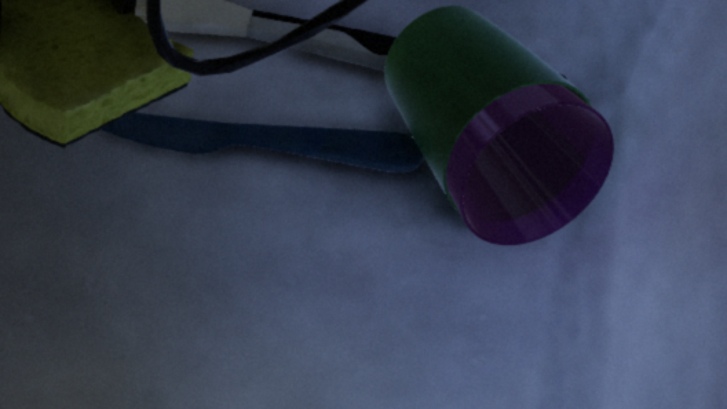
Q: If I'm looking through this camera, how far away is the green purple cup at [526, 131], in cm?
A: 93.8 centimeters
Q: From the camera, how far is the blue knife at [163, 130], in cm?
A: 91.9 centimeters
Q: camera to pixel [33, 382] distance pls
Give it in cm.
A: 80.6 centimeters
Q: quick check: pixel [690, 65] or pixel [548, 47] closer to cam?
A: Pixel [690, 65]
